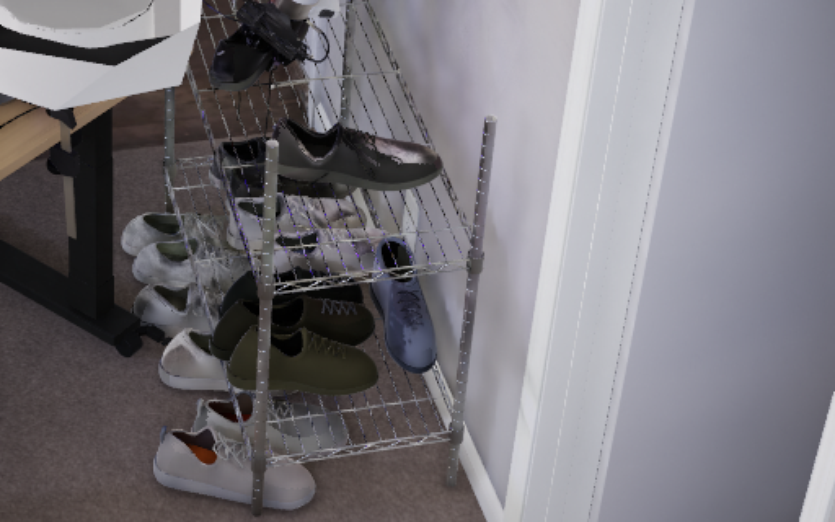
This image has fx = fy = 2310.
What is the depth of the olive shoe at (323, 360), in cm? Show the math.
Physical size: about 10.9 cm
Edge pixels: (320, 394), (326, 337)
Apparent size = sqrt((326 - 320)^2 + (394 - 337)^2) = 57 px
Depth = focal length * physical size / apparent size = 2310 * 10.9 / 57 = 441.7 cm
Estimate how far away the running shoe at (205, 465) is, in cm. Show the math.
Physical size: about 13.1 cm
Edge pixels: (199, 494), (213, 427)
Apparent size = sqrt((213 - 199)^2 + (494 - 427)^2) = 68 px
Depth = focal length * physical size / apparent size = 2310 * 13.1 / 68 = 445.0 cm
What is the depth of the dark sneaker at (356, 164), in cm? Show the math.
Physical size: about 10.1 cm
Edge pixels: (355, 185), (358, 130)
Apparent size = sqrt((358 - 355)^2 + (185 - 130)^2) = 55 px
Depth = focal length * physical size / apparent size = 2310 * 10.1 / 55 = 424.2 cm
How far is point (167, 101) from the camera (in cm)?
480.4
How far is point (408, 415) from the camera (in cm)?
461.1
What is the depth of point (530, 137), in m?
3.906
